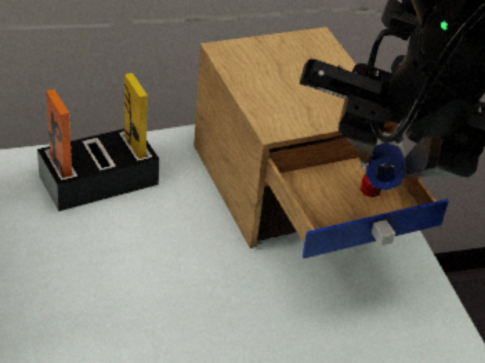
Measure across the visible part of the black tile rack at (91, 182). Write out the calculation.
Actual span ~ 10.0 cm
Edges: (41, 182), (154, 151)
Apparent span = sqrt((154 - 41)**2 + (182 - 151)**2) = 117 px
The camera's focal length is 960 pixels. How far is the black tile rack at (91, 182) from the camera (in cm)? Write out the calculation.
Distance from the camera = focal length * actual span / apparent span = 960 * 10.0 / 117 = 82.1 cm
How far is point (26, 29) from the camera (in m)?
1.19
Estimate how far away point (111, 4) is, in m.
1.20
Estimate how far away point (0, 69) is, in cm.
121.3
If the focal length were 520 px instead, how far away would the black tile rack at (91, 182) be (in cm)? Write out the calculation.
Distance from the camera = focal length * actual span / apparent span = 520 * 10.0 / 117 = 44.4 cm
